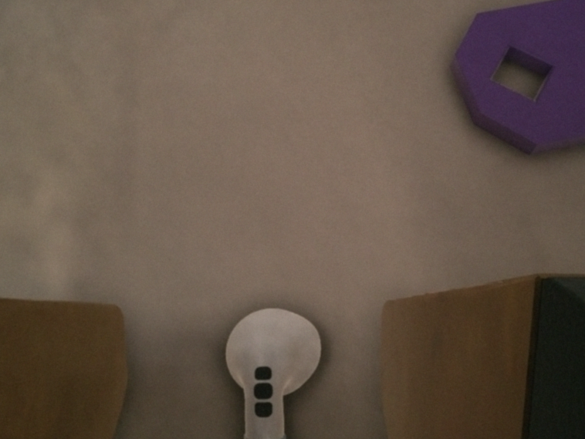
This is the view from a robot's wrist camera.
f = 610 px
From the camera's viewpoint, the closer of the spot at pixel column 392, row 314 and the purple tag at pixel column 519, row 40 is the spot at pixel column 392, row 314.
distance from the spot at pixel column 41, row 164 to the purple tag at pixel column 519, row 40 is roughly 10.8 centimetres
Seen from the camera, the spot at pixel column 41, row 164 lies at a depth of 12.7 centimetres.
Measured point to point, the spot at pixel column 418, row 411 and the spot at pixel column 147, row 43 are 10.7 centimetres apart.
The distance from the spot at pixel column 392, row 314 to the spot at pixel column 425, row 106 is 6.6 centimetres.
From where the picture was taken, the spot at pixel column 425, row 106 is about 13.6 centimetres away.
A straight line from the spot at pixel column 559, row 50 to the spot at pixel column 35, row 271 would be 12.1 centimetres long.
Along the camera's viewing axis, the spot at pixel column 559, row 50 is 13.6 centimetres out.
